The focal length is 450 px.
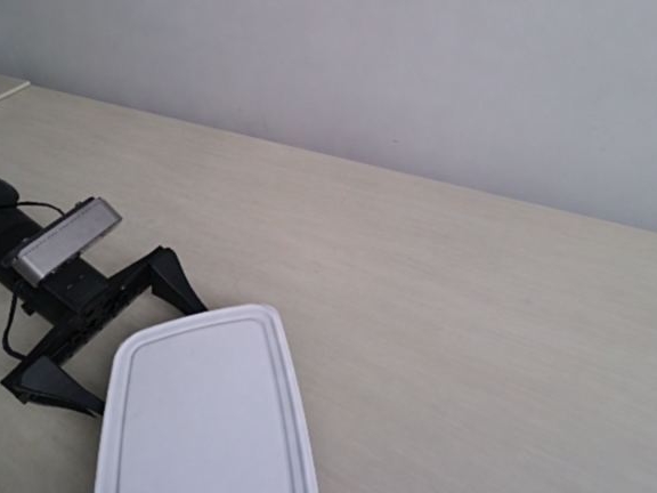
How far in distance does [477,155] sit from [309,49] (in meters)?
0.23

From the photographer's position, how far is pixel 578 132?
0.44 meters

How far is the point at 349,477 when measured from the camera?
12.62 inches

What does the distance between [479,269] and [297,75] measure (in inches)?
12.82

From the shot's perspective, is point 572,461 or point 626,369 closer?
point 572,461

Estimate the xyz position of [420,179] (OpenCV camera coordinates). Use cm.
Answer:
(11.4, -8.4, 56.4)

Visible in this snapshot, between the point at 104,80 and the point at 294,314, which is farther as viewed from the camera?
the point at 104,80

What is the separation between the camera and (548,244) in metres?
0.47

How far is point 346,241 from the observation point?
496 mm

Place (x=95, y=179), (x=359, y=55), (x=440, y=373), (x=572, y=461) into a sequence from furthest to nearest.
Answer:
1. (x=95, y=179)
2. (x=359, y=55)
3. (x=440, y=373)
4. (x=572, y=461)

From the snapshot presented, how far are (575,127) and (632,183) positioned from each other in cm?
7.9

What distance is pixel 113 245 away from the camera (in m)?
0.53

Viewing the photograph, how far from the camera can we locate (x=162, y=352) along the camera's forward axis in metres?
0.34

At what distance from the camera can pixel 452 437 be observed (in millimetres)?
336

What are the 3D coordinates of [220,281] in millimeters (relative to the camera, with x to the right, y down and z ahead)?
(-115, 37, 468)

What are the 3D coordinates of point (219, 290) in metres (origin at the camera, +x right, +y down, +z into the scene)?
(-0.114, 0.046, 0.459)

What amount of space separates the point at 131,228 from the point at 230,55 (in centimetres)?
26.7

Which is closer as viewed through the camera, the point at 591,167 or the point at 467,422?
the point at 467,422

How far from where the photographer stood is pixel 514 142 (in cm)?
47.9

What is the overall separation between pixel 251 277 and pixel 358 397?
6.85 inches

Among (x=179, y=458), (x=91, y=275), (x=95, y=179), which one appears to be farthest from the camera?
(x=95, y=179)

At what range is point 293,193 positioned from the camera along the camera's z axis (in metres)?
0.57

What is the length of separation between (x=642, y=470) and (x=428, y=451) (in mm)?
140
